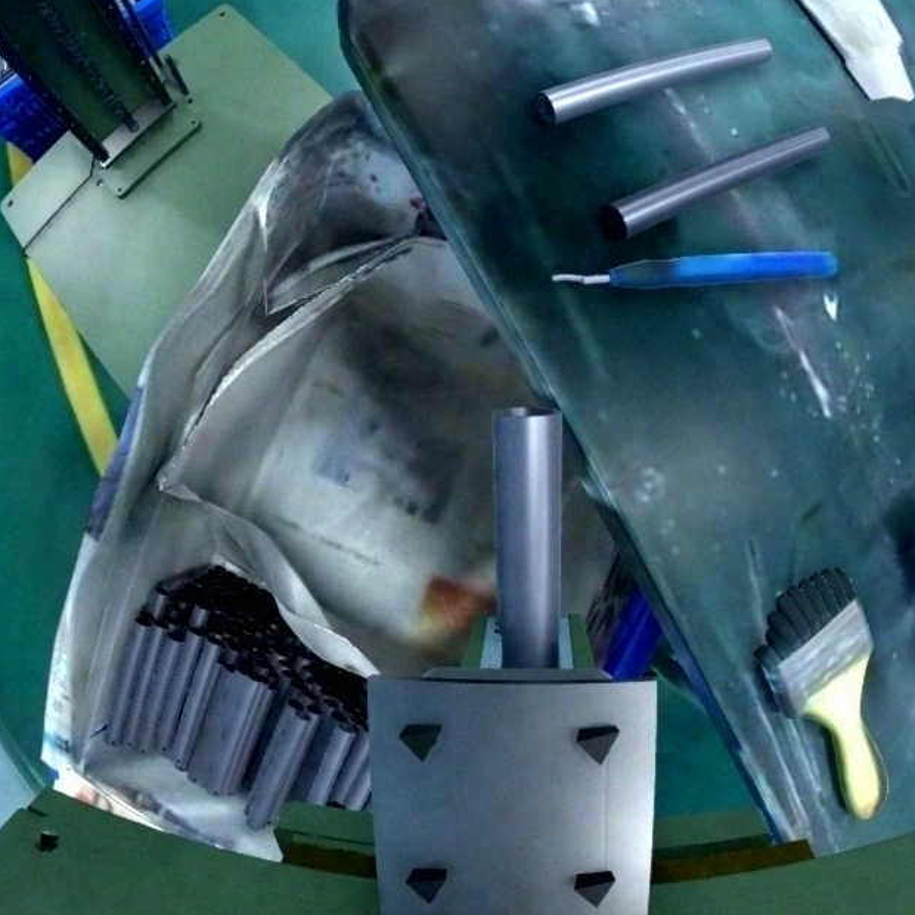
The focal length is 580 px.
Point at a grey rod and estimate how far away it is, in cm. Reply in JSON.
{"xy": [521, 446], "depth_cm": 12.3}
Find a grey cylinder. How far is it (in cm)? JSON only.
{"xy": [769, 161], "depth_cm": 23.5}
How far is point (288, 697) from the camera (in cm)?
45.4
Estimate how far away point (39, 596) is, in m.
0.802
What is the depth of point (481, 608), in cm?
69.9
